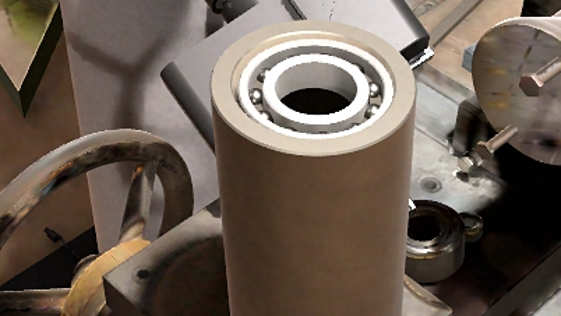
Along the viewing direction, how far away is the point at x=436, y=139?

0.749 m, roughly.

So which is further, the point at x=246, y=59 or the point at x=198, y=264?

The point at x=198, y=264 is the more distant one.

The metal cylinder housing at x=328, y=294 is it farther from camera than the point at x=88, y=123?

No

Is the point at x=151, y=216 out past 0.5 m from the camera?

Yes

